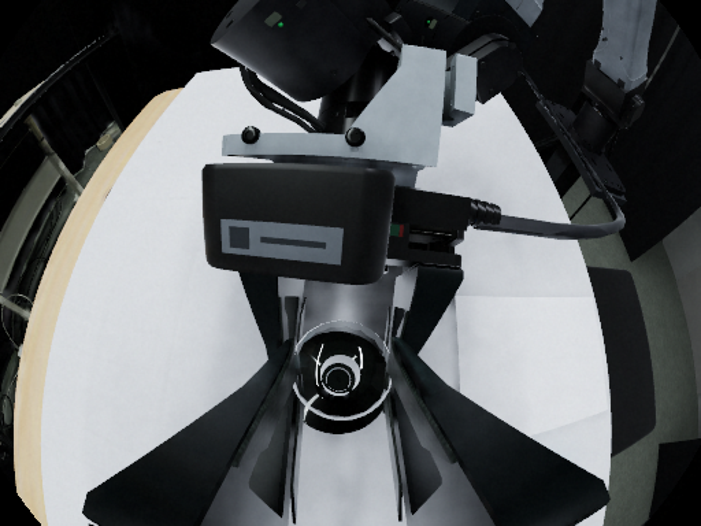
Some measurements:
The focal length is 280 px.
- the white paper sheet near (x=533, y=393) distance (gripper tips): 15.4 cm
